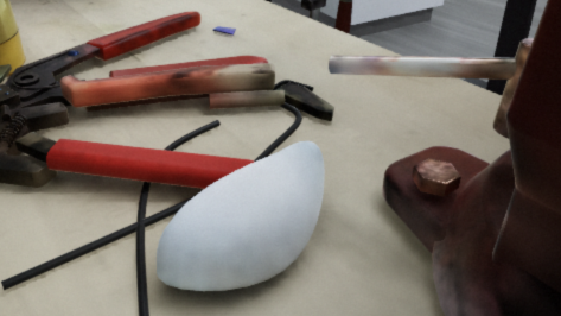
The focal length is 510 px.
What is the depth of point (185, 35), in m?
0.359
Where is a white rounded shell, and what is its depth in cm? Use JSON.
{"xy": [224, 231], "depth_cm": 15.1}
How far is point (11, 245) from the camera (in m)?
0.183
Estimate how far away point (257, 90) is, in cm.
26.4
